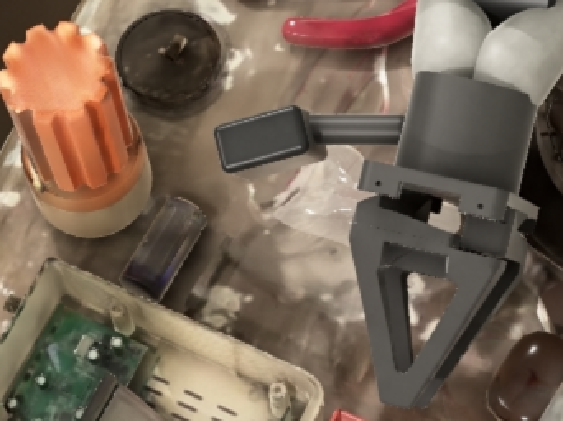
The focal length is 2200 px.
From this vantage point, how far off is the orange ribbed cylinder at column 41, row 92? 98 centimeters.
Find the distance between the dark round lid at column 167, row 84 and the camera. 111 centimeters.
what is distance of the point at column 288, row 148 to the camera 98 centimeters.
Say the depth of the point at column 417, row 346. 105 centimeters.
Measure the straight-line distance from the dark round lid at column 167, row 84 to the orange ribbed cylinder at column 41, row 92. 14 centimeters.
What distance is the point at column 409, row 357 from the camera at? 99 centimeters.
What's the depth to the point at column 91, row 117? 99 centimeters.
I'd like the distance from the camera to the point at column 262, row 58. 112 centimeters.
